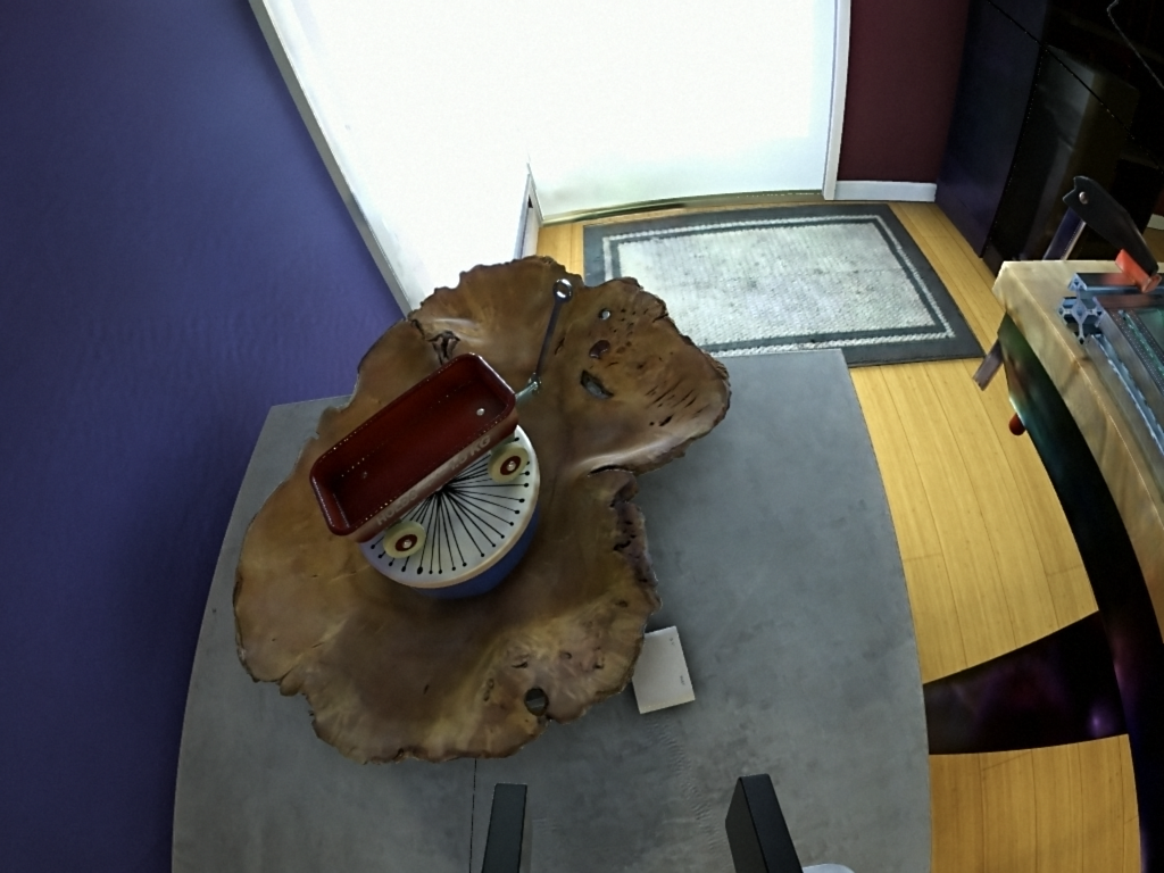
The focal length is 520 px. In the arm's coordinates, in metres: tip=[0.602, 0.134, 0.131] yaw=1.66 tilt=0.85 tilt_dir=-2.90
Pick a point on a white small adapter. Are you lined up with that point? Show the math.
White small adapter: at (670, 688)
Where the gripper would land if lowered vertically: (655, 769)
Gap right in the image ≈ 0.008 m
Gap up in the image ≈ 0.038 m
Image right, in the arm's axes = (cos(yaw), sin(yaw)) = (cos(1.66), sin(1.66)) = (-0.089, 0.996)
Image up, in the arm's axes = (-sin(yaw), cos(yaw)) = (-0.996, -0.089)
Move = gap right × image right + gap up × image up = 0.008 × (-0.089, 0.996) + 0.038 × (-0.996, -0.089) = (-0.039, 0.005) m
Goal = tip + move = (0.602, 0.134) + (-0.039, 0.005) = (0.563, 0.139) m
Distance to move = √((-0.039)² + 0.005²) = 0.039 m
Lined up (within 0.02 m)? 0.039 ≥ 0.02, so no
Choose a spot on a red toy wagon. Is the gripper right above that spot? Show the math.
Red toy wagon: at (450, 404)
Where the gripper would land if lowered vertically: (655, 769)
Gap right in the image ≈ -0.086 m
Gap up in the image ≈ 0.166 m
Image right, in the arm's axes = (cos(yaw), sin(yaw)) = (cos(1.66), sin(1.66)) = (-0.089, 0.996)
Image up, in the arm's axes = (-sin(yaw), cos(yaw)) = (-0.996, -0.089)
Move = gap right × image right + gap up × image up = -0.086 × (-0.089, 0.996) + 0.166 × (-0.996, -0.089) = (-0.158, -0.100) m
Goal = tip + move = (0.602, 0.134) + (-0.158, -0.100) = (0.444, 0.034) m
Distance to move = √((-0.158)² + (-0.100)²) = 0.187 m
Lined up (within 0.02 m)? 0.187 ≥ 0.02, so no
